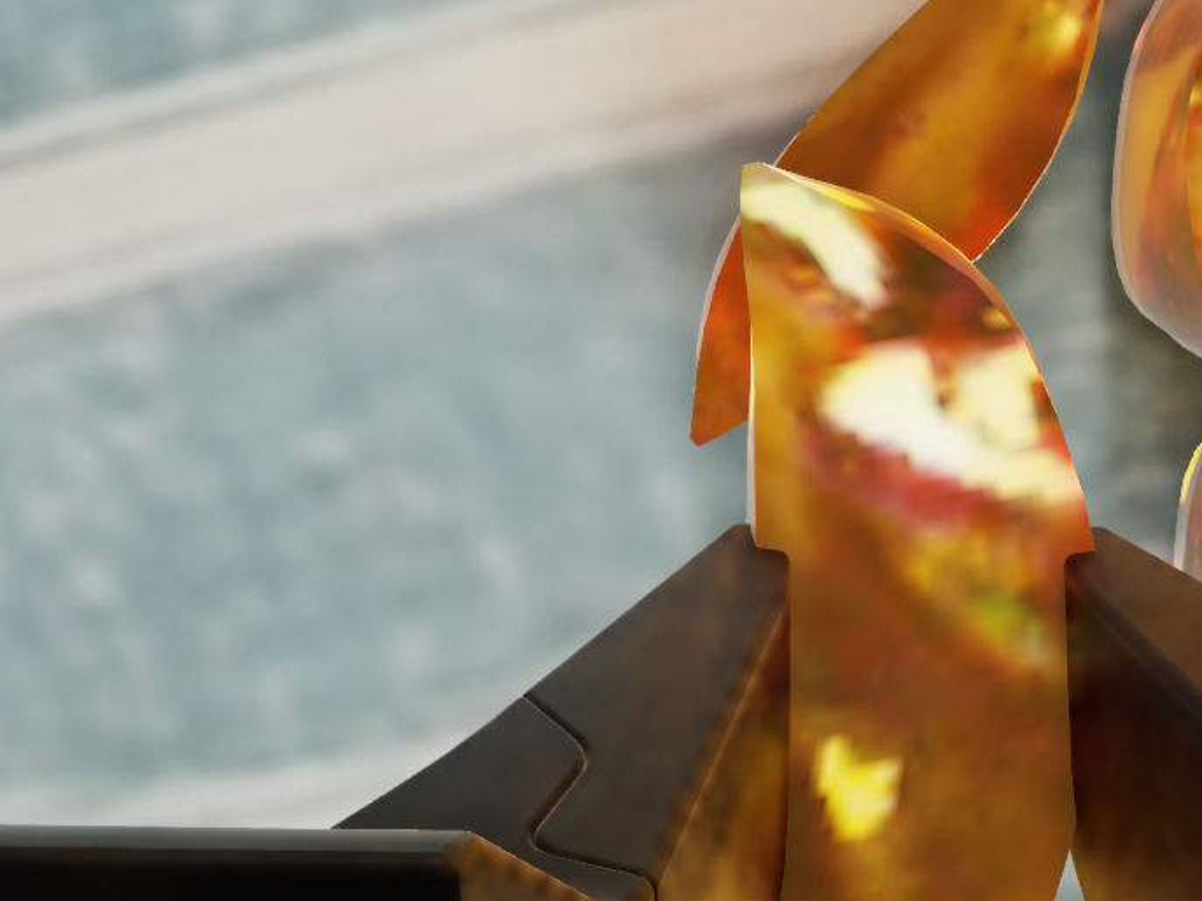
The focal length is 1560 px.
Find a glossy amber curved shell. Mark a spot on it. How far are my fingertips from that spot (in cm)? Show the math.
Where the fingertips would meet: at (913, 598), depth: about 11.1 cm
Glossy amber curved shell: at (894, 693), depth: about 9.7 cm
Forward = object depth - fingertip depth = 9.7 - 11.1 = -1.4 cm
Right of the fingertips: about -0.3 cm
Down from the fingertips: about 0.3 cm
Straight-line distance = sqrt(forward^2 + right^2 + down^2) = sqrt((-1.4)^2 + (-0.3)^2 + 0.3^2) = 1.5 cm
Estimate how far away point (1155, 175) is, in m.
0.150
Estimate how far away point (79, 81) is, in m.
0.174
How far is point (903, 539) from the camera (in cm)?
9.9
